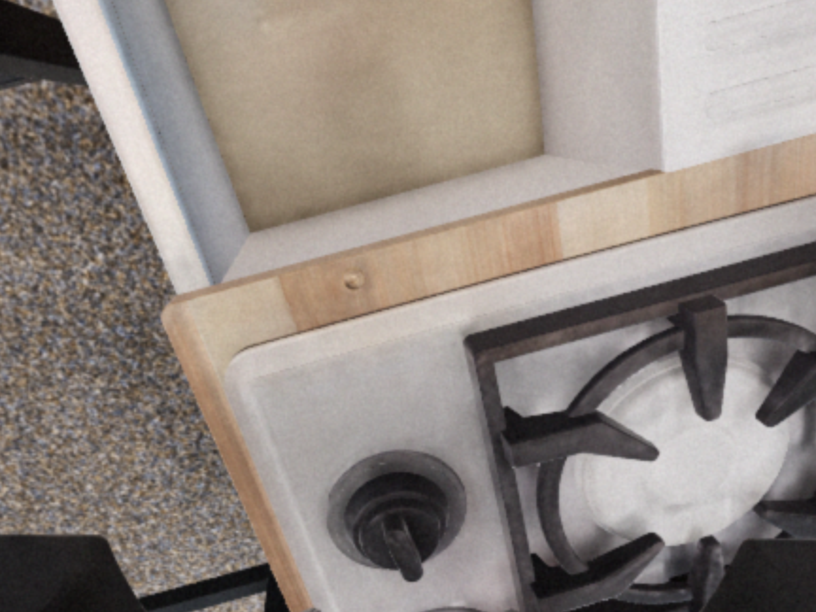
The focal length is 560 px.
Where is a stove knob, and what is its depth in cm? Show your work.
Position in the image: (407, 531)
Edge pixels: (351, 495), (440, 542)
Size in the image = √((440 - 351)² + (542 - 495)²) = 101 px
True size ≈ 3.3 cm
Depth = focal length · true size / size in the image = 560 · 3.3 / 101 = 18.3 cm
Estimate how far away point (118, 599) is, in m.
0.053
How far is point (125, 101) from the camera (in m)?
0.158
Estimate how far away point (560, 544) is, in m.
0.191
